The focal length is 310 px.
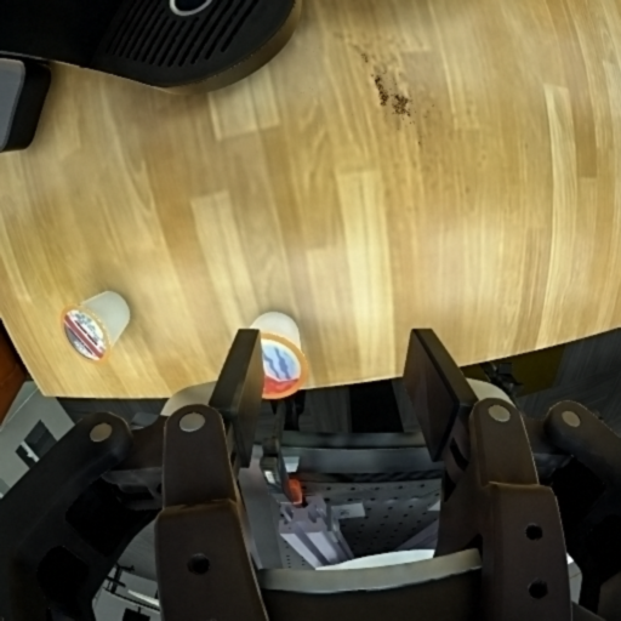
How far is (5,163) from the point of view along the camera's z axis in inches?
6.22

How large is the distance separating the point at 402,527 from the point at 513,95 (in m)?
0.475

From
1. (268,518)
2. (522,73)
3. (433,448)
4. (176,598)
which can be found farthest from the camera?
(268,518)

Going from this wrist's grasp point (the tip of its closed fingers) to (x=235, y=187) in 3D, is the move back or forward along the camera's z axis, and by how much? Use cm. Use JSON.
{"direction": "forward", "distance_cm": 7.6}

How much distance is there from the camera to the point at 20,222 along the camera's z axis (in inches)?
7.29

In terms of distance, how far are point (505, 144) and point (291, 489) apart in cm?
33.9

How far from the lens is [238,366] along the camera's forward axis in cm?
7.4

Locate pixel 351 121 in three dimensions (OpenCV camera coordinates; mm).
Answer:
(24, -112, 157)

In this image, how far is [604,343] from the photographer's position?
1.061 meters

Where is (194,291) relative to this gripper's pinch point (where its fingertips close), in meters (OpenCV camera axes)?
(-0.092, -0.027, 0.110)

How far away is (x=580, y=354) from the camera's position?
1.092m

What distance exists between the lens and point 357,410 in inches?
18.35

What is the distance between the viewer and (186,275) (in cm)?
20.6

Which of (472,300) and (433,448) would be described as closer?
(433,448)

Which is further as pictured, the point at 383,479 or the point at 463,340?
the point at 383,479

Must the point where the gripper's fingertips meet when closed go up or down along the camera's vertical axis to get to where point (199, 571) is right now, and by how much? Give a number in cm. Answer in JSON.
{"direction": "down", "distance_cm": 1.9}

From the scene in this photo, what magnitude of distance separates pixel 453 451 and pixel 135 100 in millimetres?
247

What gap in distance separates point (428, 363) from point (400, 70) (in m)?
0.171

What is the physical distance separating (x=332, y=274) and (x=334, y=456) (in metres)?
0.179

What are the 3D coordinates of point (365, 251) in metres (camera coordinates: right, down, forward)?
(0.036, -0.038, 0.194)

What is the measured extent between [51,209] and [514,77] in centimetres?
36.3

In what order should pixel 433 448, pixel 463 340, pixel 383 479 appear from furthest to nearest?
pixel 383 479 → pixel 463 340 → pixel 433 448

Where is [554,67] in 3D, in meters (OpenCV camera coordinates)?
(0.176, -0.175, 0.119)

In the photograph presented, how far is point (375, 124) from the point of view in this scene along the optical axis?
157 mm

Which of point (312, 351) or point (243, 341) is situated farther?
point (312, 351)

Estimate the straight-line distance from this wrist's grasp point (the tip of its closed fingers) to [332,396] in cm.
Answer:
116.1

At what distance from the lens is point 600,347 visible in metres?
1.071
